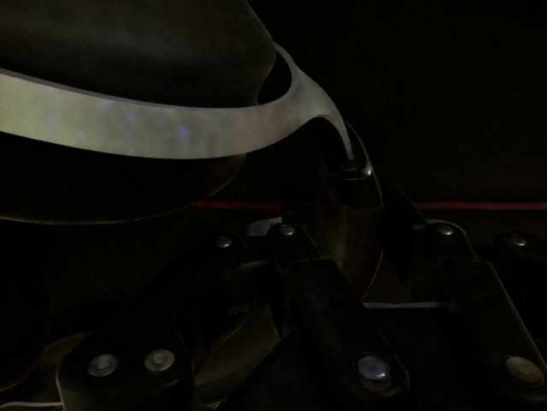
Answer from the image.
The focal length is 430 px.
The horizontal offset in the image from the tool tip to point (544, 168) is 4 in to the right.
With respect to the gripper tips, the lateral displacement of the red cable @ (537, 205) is 4 in to the right.
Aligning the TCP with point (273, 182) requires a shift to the left.
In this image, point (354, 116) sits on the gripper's right.
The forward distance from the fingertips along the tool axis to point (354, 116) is 1 in.
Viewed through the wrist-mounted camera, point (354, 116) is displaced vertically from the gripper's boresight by 1 in up.
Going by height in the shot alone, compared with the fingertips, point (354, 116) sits higher.
